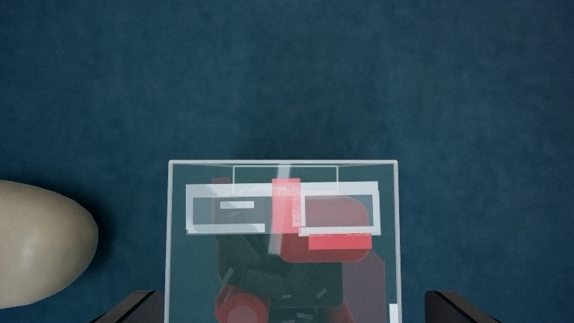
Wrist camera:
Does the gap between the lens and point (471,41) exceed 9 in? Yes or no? no
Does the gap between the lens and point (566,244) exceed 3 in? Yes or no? yes
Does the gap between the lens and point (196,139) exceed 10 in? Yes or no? no
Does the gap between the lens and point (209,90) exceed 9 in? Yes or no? no
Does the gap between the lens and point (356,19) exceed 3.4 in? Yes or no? yes
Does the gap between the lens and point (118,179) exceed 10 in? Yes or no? no
